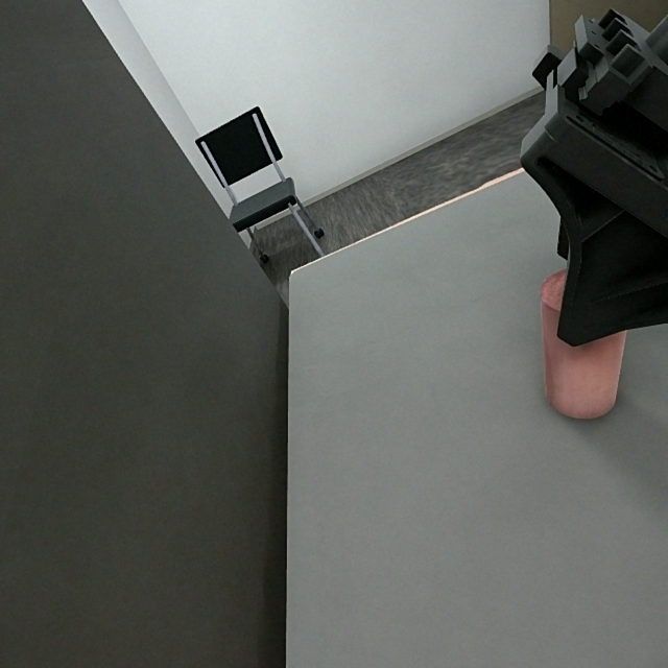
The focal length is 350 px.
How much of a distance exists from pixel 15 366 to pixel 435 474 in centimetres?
27.0

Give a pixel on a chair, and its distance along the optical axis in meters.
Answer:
(286, 198), 2.010 meters

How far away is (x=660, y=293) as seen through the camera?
0.499ft

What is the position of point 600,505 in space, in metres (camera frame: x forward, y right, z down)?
(0.214, 0.163, 0.105)

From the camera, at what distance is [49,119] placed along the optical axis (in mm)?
266

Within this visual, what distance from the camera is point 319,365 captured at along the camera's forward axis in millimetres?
408

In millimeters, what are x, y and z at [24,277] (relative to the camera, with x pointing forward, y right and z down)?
(199, -175, -32)

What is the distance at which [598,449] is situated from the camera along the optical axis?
23.6 cm

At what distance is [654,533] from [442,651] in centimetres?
13.6

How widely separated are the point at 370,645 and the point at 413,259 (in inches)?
16.12

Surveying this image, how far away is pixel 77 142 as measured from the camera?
0.936 feet

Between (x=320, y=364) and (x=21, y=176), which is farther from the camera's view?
(x=320, y=364)

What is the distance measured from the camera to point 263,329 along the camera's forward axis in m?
0.500

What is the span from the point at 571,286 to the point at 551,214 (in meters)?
0.340

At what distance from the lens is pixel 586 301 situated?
0.554 feet

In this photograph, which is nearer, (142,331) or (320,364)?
(142,331)

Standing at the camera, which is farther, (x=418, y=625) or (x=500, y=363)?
(x=500, y=363)

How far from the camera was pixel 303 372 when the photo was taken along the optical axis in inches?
16.20
